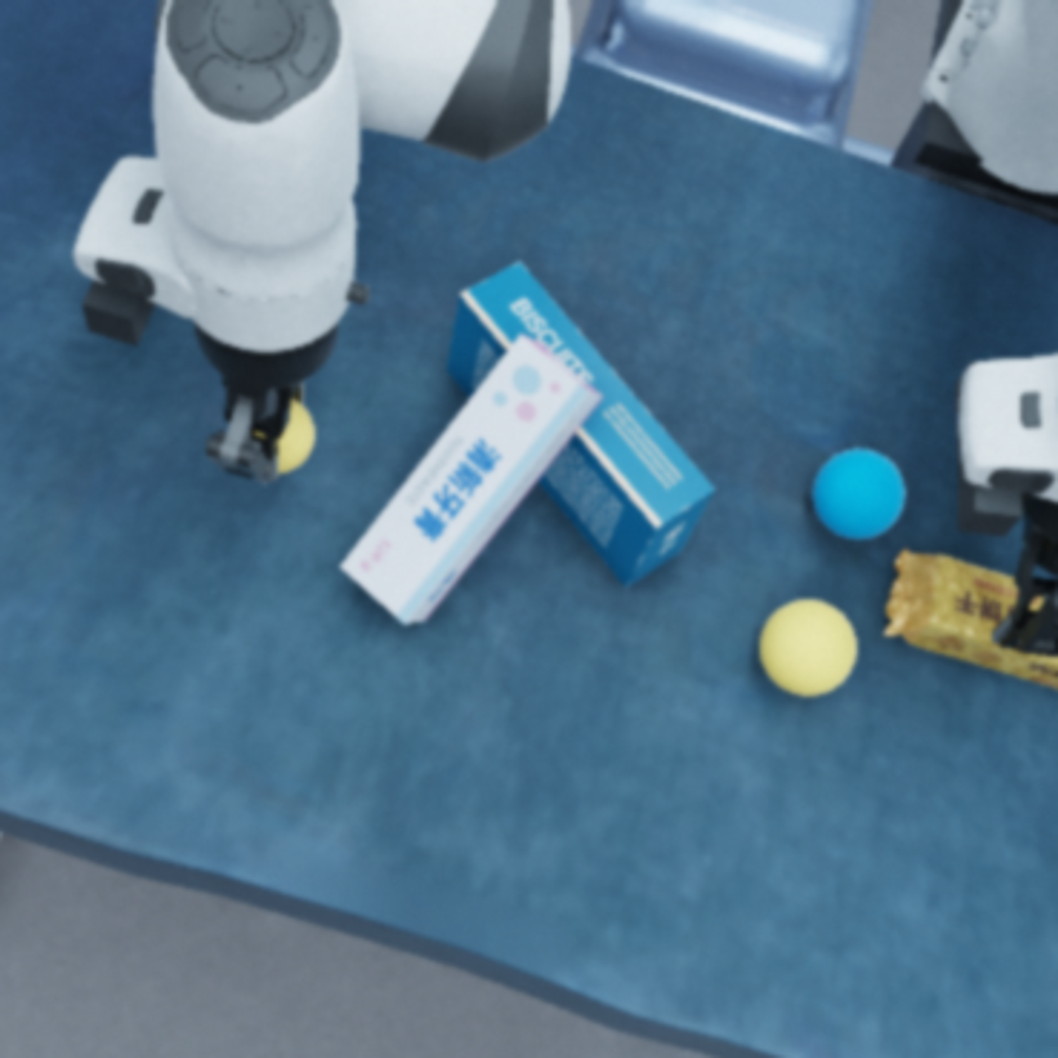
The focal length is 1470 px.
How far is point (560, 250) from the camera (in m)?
1.084
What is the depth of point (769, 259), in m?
1.118
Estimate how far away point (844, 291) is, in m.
1.119
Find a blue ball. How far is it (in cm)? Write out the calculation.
Location: (841, 483)
Opposite edges: (814, 494), (905, 494)
Span in pixels = 905 - 814 = 91 px
Real span ≈ 6.1 cm
Depth = focal length · real span / span in pixels = 1470 · 6.1 / 91 = 98.5 cm
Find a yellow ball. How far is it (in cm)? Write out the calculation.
Location: (798, 640)
Opposite edges: (765, 626), (851, 669)
Span in pixels = √((851 - 765)² + (669 - 626)²) = 96 px
Real span ≈ 6.1 cm
Depth = focal length · real span / span in pixels = 1470 · 6.1 / 96 = 93.4 cm
